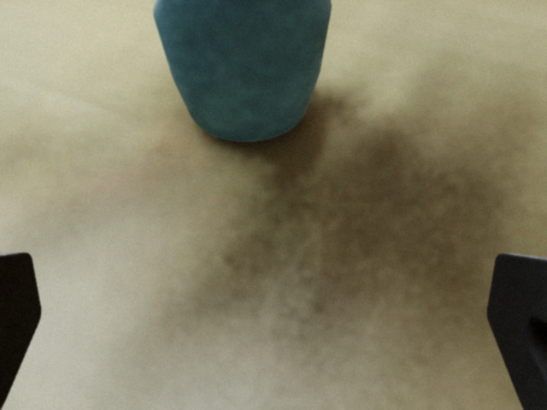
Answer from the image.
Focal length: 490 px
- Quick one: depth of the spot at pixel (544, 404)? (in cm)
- Around 7.8 cm.
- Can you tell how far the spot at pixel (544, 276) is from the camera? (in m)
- Around 0.078 m.
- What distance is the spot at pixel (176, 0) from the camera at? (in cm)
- Around 20.1 cm.
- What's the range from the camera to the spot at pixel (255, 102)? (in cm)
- Around 21.8 cm.
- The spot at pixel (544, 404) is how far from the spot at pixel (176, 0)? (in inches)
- Around 7.4 in.
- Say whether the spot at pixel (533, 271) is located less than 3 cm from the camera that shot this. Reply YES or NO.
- NO.
